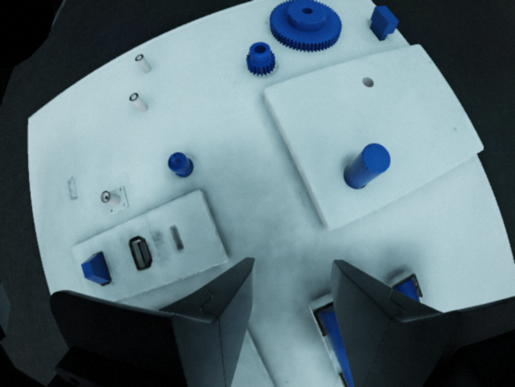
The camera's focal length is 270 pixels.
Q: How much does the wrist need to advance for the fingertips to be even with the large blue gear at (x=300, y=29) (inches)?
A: 4.6 inches from the fingertips.
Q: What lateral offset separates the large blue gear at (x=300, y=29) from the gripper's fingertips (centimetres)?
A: It comes to 1.1 centimetres right.
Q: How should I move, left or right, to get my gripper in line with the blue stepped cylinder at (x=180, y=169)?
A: For the blue stepped cylinder at (x=180, y=169), it's left.
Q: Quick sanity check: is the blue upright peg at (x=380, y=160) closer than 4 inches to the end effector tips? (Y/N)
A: Y
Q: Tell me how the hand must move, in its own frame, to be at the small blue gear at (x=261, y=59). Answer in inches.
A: Shift 0.8 inches left, 4.3 inches up and 3.7 inches forward.
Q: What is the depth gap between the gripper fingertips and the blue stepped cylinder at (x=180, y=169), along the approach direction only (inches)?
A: 2.5 inches ahead.
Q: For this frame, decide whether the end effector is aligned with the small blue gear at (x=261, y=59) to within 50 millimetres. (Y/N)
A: N
